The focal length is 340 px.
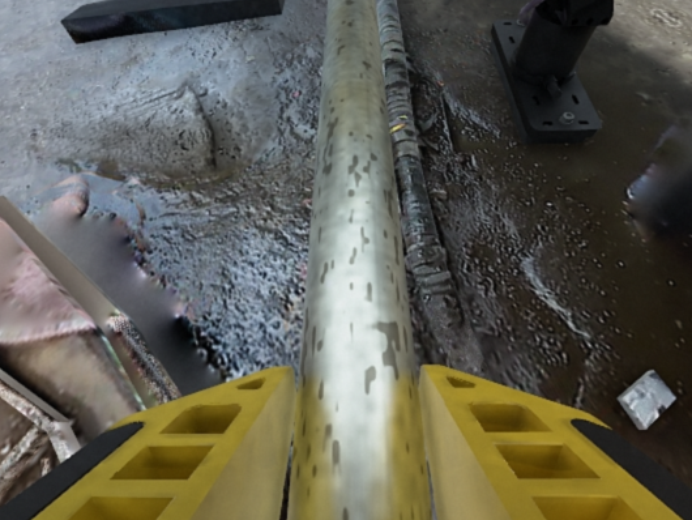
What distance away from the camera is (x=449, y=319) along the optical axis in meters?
0.27

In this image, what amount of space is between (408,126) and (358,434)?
330mm

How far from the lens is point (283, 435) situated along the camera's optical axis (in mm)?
81

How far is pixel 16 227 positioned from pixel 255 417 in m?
0.27

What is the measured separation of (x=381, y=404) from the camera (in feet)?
0.26

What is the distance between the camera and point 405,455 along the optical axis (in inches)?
2.98

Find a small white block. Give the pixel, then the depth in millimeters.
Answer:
[643, 397], 228 millimeters

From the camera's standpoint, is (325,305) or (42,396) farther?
(42,396)

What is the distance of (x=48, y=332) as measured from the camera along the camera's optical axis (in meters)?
0.18

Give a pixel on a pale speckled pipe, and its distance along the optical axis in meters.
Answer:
(376, 506), 0.068 meters

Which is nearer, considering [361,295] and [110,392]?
[361,295]

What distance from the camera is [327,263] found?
103mm

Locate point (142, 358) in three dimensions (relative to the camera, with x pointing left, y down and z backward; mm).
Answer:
(105, 51, -180)

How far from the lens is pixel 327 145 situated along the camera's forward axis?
13.6 centimetres

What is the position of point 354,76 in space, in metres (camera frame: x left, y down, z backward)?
(-0.004, -0.085, -0.156)

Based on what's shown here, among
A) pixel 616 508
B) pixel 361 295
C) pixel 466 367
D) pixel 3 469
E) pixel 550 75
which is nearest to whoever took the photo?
pixel 616 508

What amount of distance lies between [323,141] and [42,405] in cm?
16.9

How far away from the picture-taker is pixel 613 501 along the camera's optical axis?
4.2 cm

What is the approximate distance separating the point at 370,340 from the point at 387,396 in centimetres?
1.4
